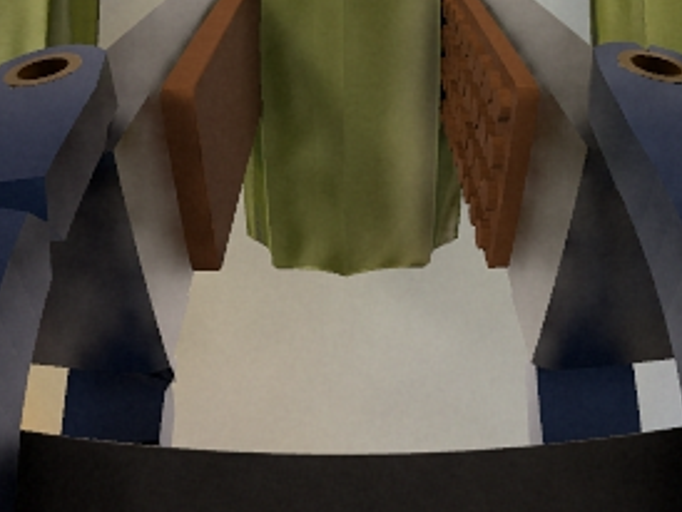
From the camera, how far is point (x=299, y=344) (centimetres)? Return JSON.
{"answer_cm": 14.6}
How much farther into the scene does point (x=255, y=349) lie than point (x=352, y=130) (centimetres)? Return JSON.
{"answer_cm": 6.7}
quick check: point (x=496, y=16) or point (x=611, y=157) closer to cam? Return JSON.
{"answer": "point (x=611, y=157)"}
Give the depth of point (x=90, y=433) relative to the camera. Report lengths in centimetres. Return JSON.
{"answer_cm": 4.7}
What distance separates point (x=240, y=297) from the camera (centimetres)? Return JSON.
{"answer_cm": 14.4}
